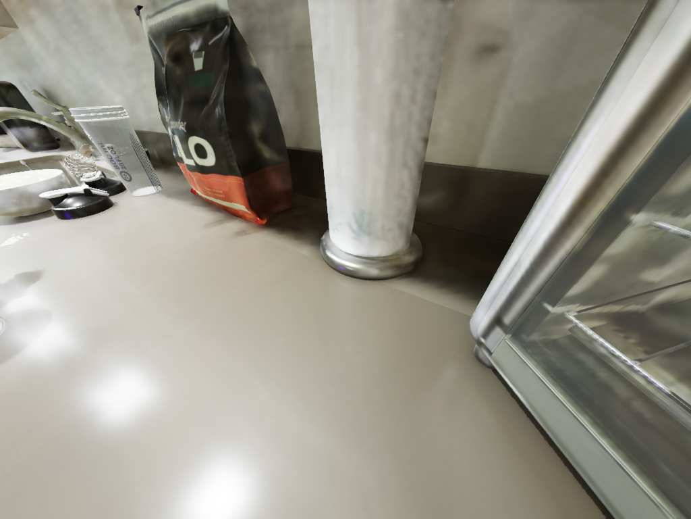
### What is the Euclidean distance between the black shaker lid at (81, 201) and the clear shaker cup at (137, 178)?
0.115 m

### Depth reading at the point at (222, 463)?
0.154 m

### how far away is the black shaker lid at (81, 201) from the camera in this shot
0.472 m

